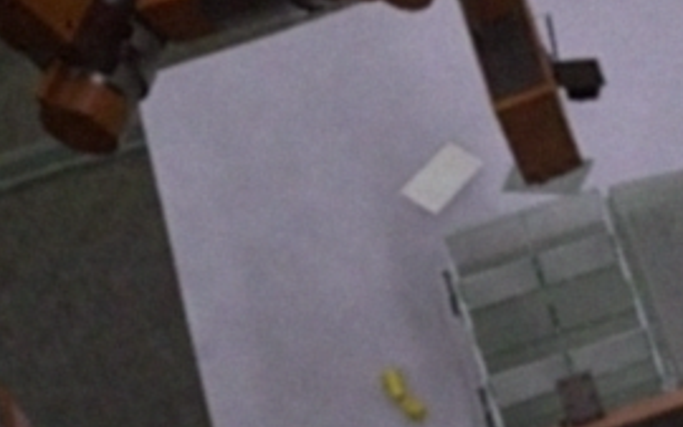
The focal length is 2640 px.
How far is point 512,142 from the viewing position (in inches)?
70.85

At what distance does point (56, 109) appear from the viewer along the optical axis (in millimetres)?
1869

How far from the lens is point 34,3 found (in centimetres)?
183.1

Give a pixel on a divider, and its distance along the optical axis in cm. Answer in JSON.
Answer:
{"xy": [535, 377], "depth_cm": 197.4}

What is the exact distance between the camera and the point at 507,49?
1.802 m

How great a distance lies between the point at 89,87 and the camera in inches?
73.59
